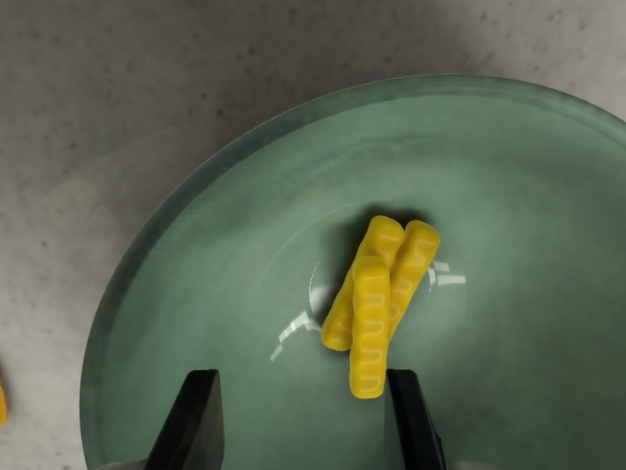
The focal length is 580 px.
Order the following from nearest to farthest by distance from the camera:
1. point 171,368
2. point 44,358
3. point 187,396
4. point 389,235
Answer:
1. point 187,396
2. point 171,368
3. point 389,235
4. point 44,358

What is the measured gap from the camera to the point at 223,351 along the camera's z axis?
20.2cm

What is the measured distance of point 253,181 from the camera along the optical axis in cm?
16.5

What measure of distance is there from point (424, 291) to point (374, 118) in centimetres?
9.3

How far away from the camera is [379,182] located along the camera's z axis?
200 mm

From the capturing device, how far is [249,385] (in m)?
0.210

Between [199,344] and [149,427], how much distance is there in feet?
0.110

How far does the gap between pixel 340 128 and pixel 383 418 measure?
0.405 feet

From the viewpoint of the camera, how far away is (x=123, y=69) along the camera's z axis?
194mm

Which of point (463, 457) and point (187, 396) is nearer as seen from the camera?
point (187, 396)

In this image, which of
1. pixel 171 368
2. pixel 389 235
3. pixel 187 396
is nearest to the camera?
pixel 187 396

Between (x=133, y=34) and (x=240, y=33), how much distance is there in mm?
35

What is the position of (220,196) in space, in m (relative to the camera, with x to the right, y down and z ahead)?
(-0.024, -0.010, 0.152)

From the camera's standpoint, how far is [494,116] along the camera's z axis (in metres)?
0.143

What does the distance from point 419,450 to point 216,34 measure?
0.490 ft

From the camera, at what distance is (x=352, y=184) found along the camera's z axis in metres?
0.198

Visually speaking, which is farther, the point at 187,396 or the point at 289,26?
the point at 289,26

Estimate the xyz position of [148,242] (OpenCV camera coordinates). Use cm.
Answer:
(-3.4, 0.2, 12.3)

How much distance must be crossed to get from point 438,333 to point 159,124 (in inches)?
5.09

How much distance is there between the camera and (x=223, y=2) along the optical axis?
0.191 m

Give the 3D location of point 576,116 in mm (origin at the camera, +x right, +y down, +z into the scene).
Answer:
(57, -25, 124)

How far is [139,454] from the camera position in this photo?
6.18 inches

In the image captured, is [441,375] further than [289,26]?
Yes
